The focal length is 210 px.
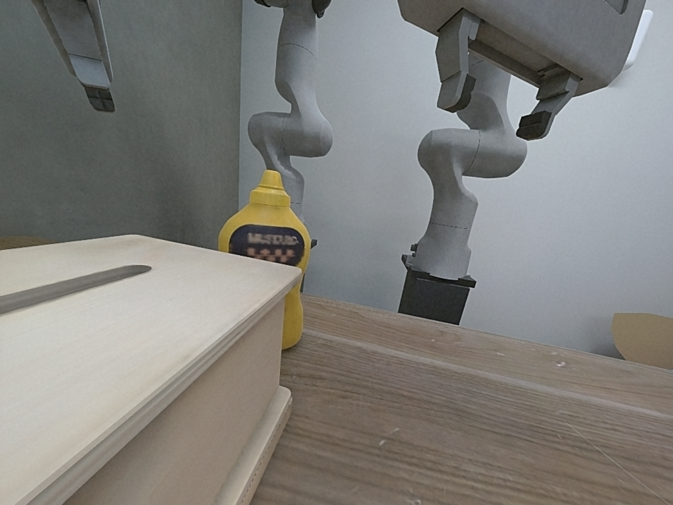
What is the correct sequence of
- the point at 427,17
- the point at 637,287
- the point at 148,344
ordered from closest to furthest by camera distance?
the point at 148,344
the point at 427,17
the point at 637,287

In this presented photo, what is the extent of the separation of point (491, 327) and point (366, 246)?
0.82 m

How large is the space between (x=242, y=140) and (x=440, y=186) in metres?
1.09

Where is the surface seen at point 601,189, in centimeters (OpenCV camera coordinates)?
(119.3, -28.2, 94.5)

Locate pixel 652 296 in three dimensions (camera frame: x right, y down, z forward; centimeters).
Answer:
(150.8, 20.8, 100.1)

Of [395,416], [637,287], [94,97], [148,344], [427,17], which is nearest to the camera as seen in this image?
[148,344]

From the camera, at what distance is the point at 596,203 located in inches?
37.77

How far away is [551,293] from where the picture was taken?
3.512 ft

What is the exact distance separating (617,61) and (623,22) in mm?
24

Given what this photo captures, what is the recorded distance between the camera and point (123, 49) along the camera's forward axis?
0.61 m

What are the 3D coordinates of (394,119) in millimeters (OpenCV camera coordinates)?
(282, -645, 1018)

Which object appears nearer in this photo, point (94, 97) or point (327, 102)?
point (94, 97)

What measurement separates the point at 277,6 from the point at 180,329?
2.531ft

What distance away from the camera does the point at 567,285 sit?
1.05 meters

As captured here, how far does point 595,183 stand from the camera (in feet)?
3.10

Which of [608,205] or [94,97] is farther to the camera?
[608,205]

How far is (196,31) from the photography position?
2.693 feet

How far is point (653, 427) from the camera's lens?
0.697ft

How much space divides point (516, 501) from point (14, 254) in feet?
1.09

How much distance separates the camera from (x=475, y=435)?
0.587ft

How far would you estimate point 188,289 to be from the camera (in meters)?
0.10

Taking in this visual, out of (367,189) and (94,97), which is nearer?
(94,97)

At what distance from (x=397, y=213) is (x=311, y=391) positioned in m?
1.03
